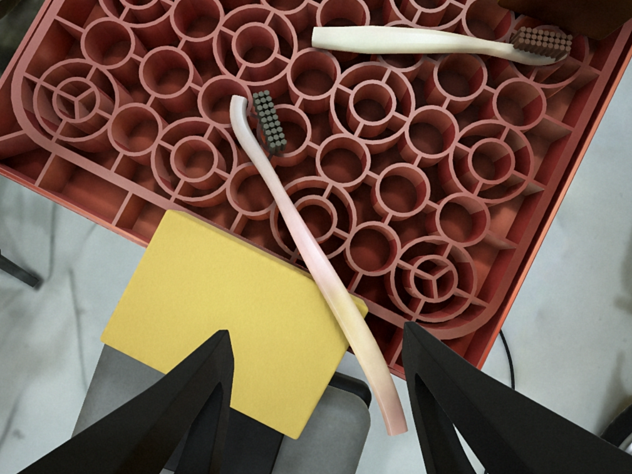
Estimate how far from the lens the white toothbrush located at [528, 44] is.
7.7 inches

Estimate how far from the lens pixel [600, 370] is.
32.4 inches

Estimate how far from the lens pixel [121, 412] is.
2.7 inches

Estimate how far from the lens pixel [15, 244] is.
32.5 inches

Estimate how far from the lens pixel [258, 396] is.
7.2 inches

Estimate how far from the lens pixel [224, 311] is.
7.2 inches

